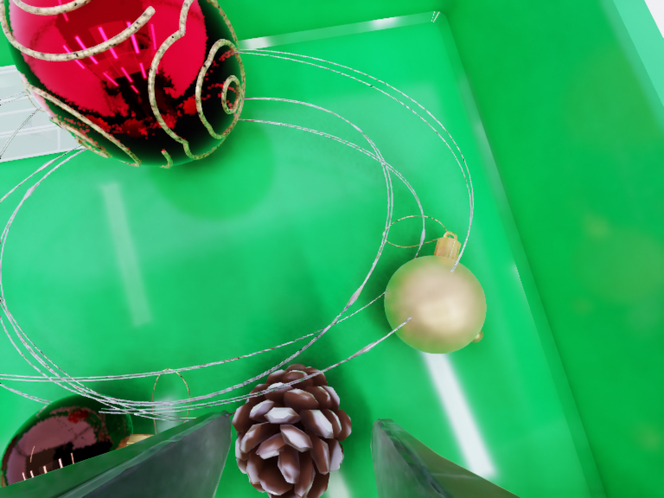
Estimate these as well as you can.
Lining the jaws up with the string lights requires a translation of 102 millimetres left and 81 millimetres up.
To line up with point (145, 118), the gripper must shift left.
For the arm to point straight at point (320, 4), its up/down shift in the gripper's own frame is 131 millimetres up.
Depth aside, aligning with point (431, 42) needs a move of 60 millimetres right and 118 millimetres up.
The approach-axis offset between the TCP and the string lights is 55 millimetres.
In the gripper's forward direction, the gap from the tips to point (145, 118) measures 24 millimetres.
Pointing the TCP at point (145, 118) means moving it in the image up.
